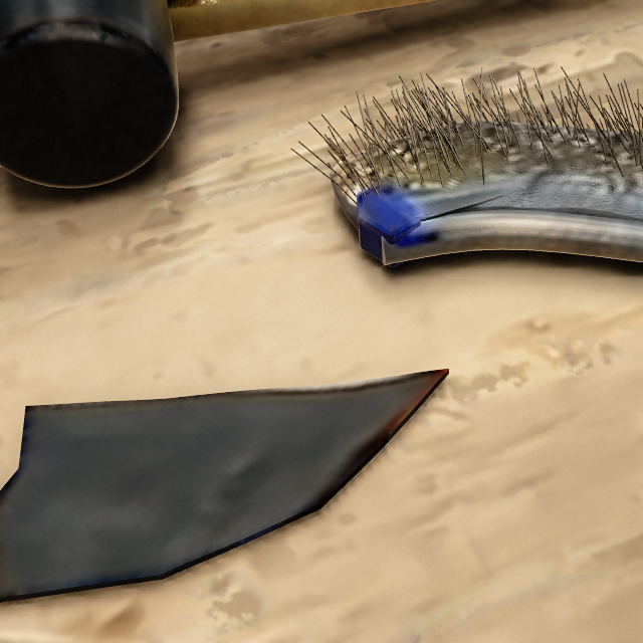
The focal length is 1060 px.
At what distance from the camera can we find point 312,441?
0.241 meters

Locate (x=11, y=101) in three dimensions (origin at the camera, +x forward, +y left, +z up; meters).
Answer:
(0.267, 0.078, 0.056)

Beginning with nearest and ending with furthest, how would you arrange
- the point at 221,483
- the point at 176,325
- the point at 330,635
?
the point at 330,635 < the point at 221,483 < the point at 176,325

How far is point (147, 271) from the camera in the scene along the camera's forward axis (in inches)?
11.10

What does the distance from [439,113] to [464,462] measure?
0.344 feet

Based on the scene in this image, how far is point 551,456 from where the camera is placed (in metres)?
0.237

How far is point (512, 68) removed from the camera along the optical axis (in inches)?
12.71

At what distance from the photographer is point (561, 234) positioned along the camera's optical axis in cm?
26.3

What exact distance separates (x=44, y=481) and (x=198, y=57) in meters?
0.158

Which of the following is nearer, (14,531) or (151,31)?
(14,531)

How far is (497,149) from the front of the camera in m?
0.277

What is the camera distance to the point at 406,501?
23.3 centimetres

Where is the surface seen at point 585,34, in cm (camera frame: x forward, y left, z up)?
(33.1, -8.2, 9.0)

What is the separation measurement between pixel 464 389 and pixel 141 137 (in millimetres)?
112

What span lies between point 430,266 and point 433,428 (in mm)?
50

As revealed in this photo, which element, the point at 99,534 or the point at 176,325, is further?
the point at 176,325

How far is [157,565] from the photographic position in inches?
8.82
